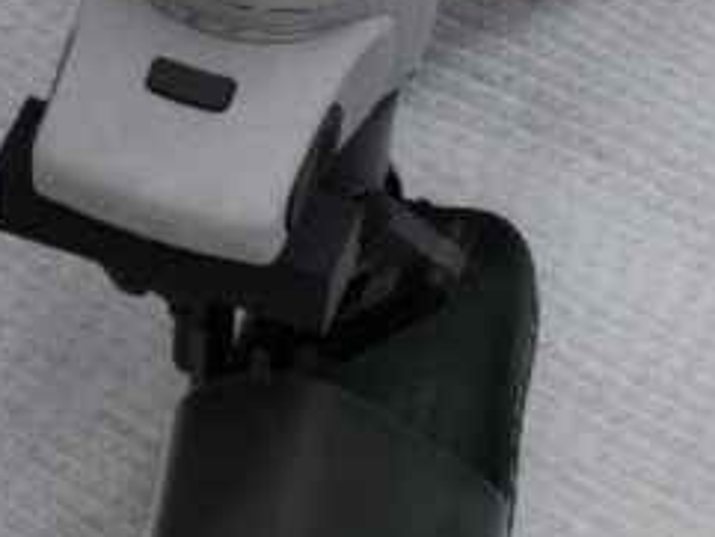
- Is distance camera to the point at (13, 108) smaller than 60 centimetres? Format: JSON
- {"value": false}
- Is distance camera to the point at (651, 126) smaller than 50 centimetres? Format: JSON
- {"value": false}
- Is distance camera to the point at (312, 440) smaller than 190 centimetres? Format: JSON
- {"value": true}
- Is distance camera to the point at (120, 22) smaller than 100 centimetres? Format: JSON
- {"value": true}
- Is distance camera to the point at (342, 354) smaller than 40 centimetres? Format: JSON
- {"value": false}
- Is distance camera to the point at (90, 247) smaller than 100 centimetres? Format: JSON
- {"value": true}
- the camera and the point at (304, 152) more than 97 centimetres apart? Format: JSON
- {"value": false}
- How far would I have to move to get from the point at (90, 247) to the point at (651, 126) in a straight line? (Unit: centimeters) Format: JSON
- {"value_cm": 34.0}
